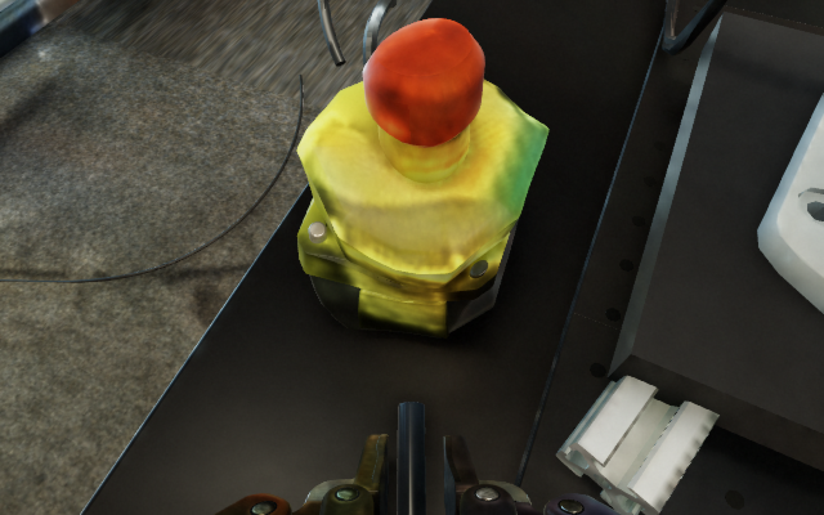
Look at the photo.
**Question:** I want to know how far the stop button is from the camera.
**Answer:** About 16.4 cm

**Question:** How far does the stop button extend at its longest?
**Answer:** About 11.3 cm

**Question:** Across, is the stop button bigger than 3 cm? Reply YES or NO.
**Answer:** YES

